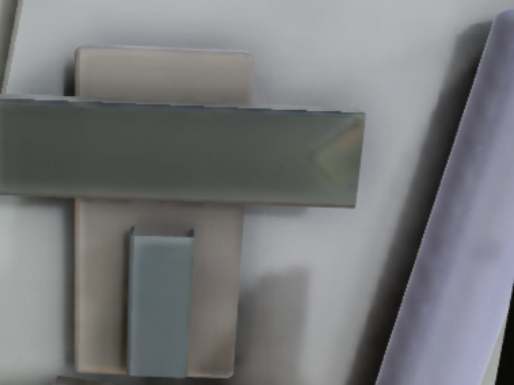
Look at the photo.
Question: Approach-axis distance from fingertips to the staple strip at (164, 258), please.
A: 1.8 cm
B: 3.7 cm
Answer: B: 3.7 cm

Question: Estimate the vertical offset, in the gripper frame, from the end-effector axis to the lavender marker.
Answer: down by 1.9 cm

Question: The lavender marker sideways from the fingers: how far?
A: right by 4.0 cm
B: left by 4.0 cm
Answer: A: right by 4.0 cm

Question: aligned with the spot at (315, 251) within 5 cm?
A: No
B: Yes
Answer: B: Yes

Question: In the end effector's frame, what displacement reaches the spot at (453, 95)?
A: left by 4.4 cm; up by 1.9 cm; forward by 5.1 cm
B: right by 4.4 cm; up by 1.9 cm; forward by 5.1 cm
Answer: B: right by 4.4 cm; up by 1.9 cm; forward by 5.1 cm

